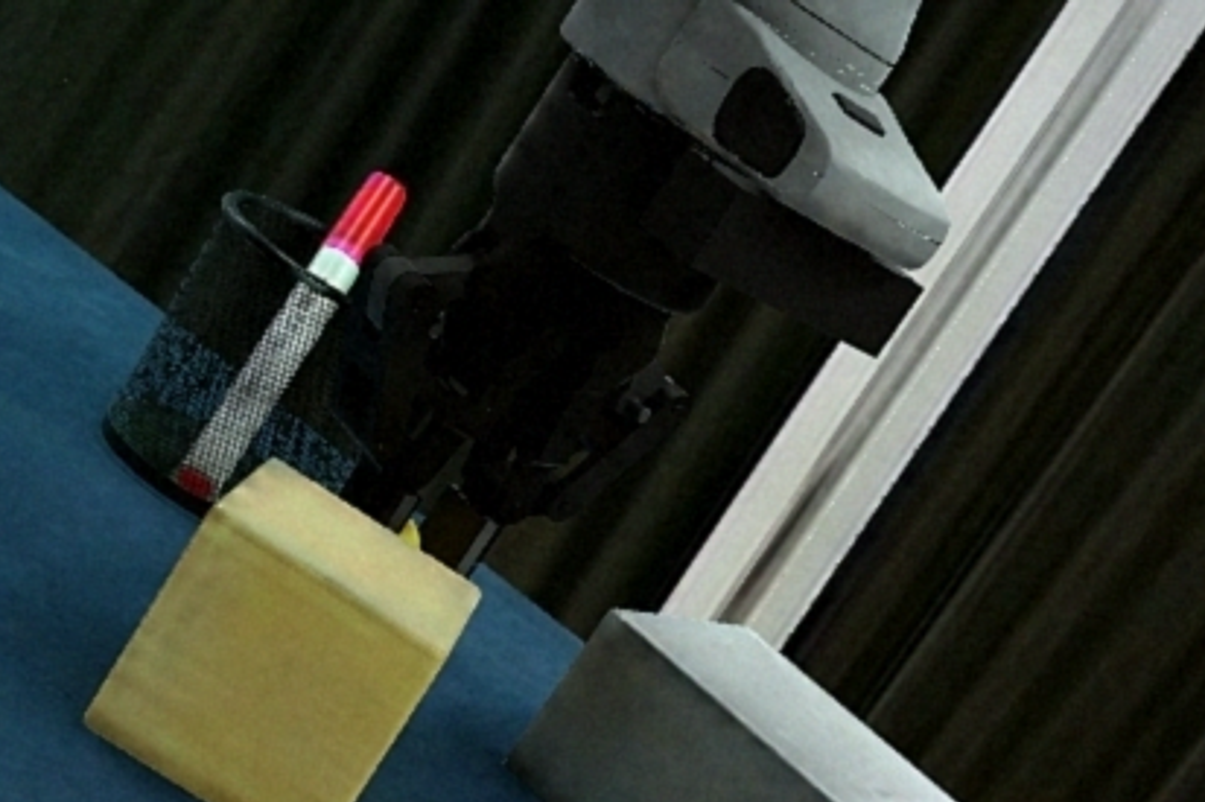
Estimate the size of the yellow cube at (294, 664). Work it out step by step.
True size ≈ 7.2 cm
Opposite edges: (166, 583), (399, 731)
Size in the image = √((399 − 166)² + (731 − 583)²) = 276 px
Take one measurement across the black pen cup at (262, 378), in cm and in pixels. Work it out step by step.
True size ≈ 9.3 cm
Opposite edges: (189, 512), (319, 277)
Size in the image = √((319 − 189)² + (512 − 277)²) = 269 px
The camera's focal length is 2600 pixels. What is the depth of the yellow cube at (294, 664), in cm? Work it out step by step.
Depth = focal length × true size / size in the image = 2600 × 7.2 / 276 = 67.8 cm
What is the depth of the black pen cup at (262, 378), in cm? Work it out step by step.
Depth = focal length × true size / size in the image = 2600 × 9.3 / 269 = 89.9 cm
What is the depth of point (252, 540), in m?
0.67
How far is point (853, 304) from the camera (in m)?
0.74
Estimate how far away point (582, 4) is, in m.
0.75
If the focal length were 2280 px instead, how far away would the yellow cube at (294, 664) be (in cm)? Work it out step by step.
Depth = focal length × true size / size in the image = 2280 × 7.2 / 276 = 59.5 cm
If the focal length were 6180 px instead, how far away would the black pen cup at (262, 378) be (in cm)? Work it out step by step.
Depth = focal length × true size / size in the image = 6180 × 9.3 / 269 = 213.7 cm
